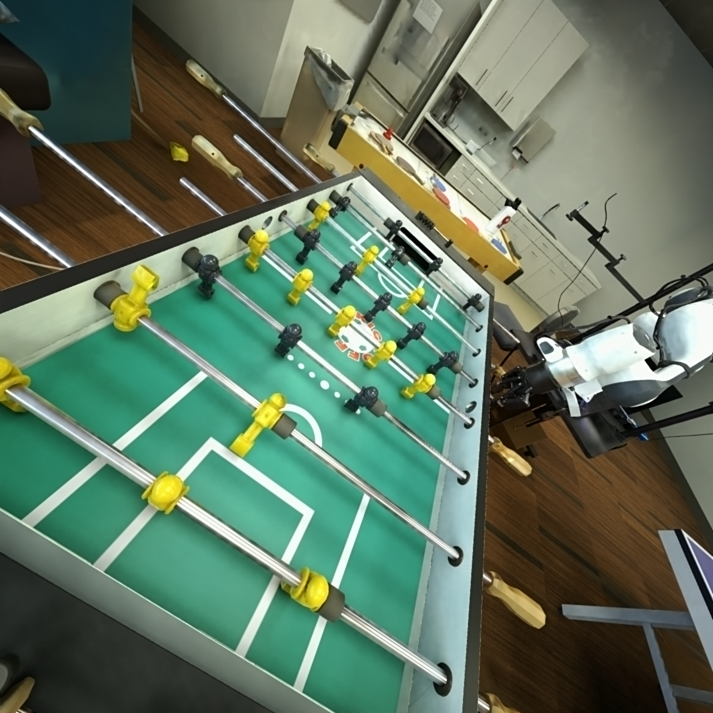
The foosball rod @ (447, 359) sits 78.6cm from the camera.
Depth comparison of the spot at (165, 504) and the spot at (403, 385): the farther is the spot at (403, 385).
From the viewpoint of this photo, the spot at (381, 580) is 48.1cm away.
